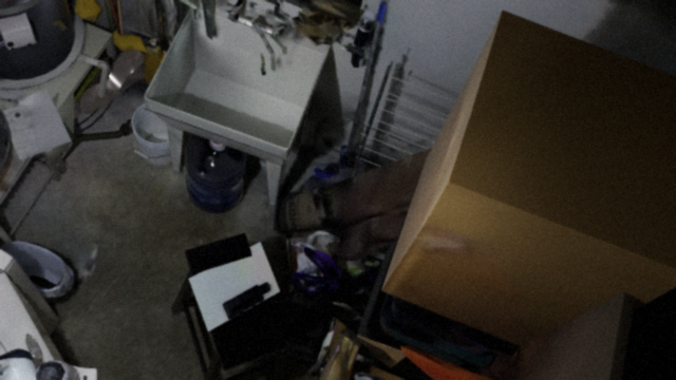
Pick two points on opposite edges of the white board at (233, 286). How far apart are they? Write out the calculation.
Physical span ≈ 29.4 cm
Opposite edges: (198, 304), (271, 268)
Apparent span = √((271 - 198)² + (304 - 268)²) = 81 px
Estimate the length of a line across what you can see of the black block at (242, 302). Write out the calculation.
Physical span ≈ 17.9 cm
Opposite edges: (225, 312), (269, 287)
Apparent span = √((269 - 225)² + (312 - 287)²) = 51 px
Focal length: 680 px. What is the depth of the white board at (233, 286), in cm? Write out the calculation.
Depth = focal length · physical span / apparent span = 680 · 29.4 / 81 = 246.8 cm
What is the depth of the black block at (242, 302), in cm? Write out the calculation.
Depth = focal length · physical span / apparent span = 680 · 17.9 / 51 = 238.7 cm
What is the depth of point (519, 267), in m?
1.645
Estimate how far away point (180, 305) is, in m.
2.923
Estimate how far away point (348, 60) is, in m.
2.848
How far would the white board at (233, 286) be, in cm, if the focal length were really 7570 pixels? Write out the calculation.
Depth = focal length · physical span / apparent span = 7570 · 29.4 / 81 = 2747.6 cm
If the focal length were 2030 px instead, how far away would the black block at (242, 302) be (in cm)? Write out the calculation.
Depth = focal length · physical span / apparent span = 2030 · 17.9 / 51 = 712.5 cm
